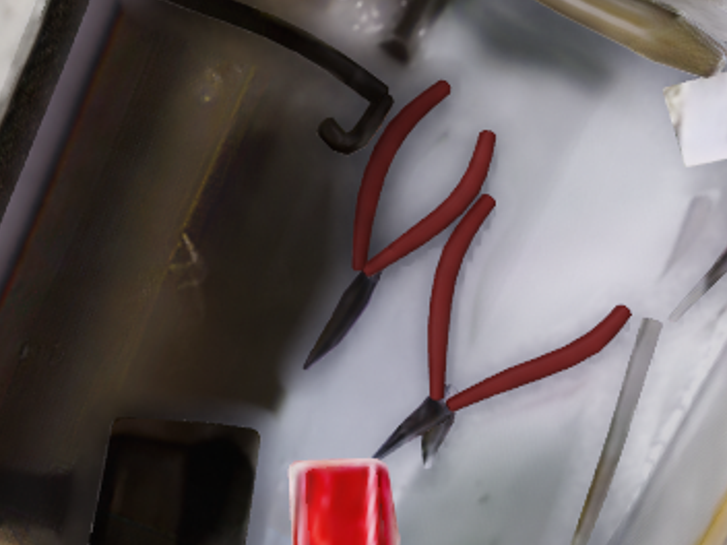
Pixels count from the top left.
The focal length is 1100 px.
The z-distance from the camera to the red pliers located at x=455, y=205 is 479 millimetres.
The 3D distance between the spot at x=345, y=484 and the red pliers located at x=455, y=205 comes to 263 millimetres.
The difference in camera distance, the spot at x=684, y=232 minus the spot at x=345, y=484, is 269 millimetres.
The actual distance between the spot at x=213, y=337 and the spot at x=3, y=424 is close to 102 millimetres.
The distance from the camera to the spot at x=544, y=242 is 493 millimetres.
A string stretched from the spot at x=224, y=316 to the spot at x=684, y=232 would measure 203 millimetres.
